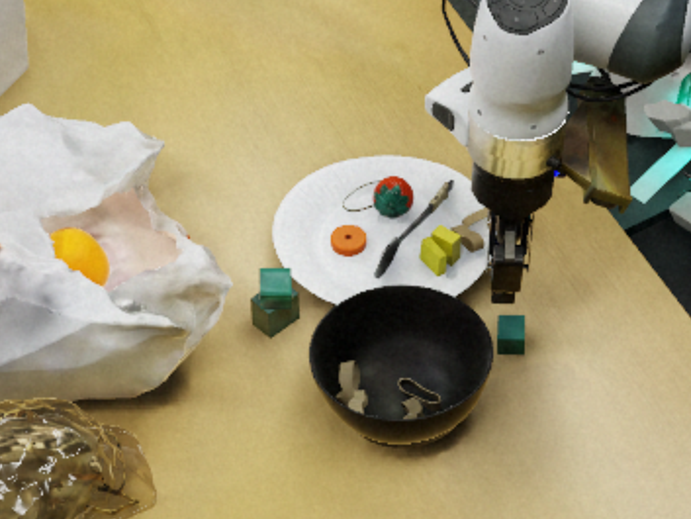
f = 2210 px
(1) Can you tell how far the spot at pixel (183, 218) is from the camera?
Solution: Around 2.26 m.
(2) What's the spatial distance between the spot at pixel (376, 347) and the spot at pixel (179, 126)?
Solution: Around 0.39 m.
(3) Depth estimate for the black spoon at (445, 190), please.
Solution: Around 2.24 m.
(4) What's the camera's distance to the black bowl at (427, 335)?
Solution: Around 2.11 m.
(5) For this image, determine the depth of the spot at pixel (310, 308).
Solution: Around 2.17 m.
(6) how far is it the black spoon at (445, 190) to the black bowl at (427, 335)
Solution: Around 0.19 m.
